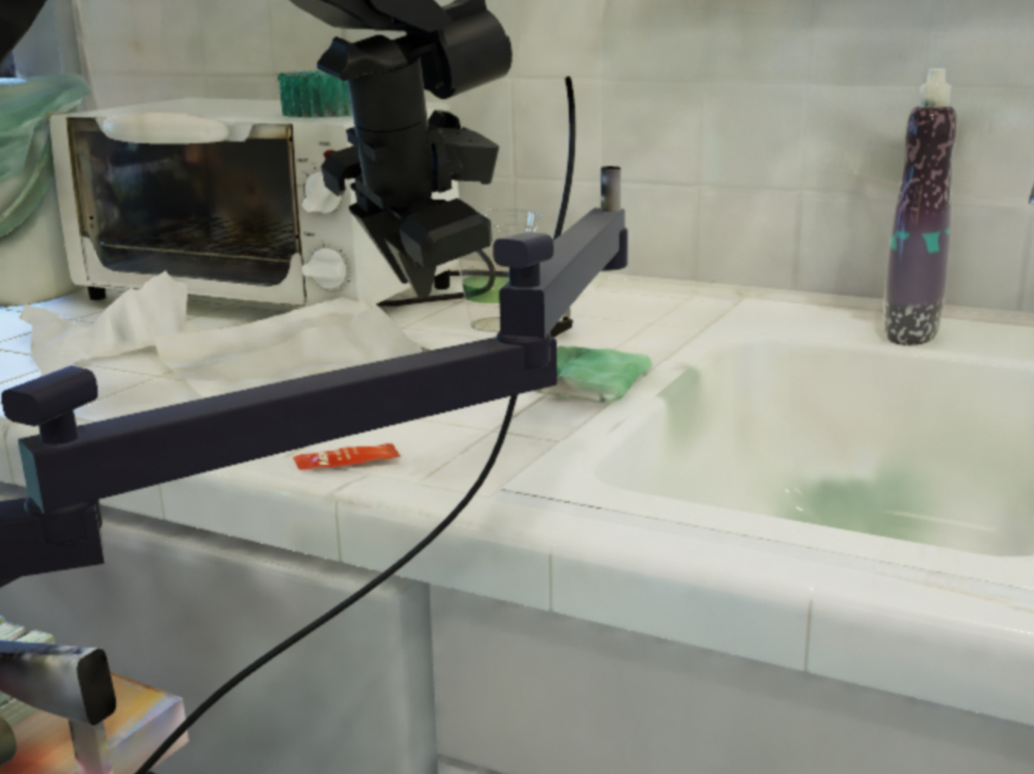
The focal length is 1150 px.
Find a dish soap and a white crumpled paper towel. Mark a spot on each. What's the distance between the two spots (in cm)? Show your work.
Dish soap: pixel (923, 154), depth ≈ 101.8 cm
White crumpled paper towel: pixel (119, 329), depth ≈ 108.2 cm
Difference across the image ≈ 75.0 cm
Depth difference = 108.2 − 101.8 = 6.4 cm
Total distance = √(difference across the image² + depth difference²) = √(75.0² + 6.4²) = 75.3 cm
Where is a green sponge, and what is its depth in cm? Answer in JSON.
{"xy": [621, 371], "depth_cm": 96.7}
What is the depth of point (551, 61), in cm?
126.2
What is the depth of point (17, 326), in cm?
117.5
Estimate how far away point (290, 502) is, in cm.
77.5
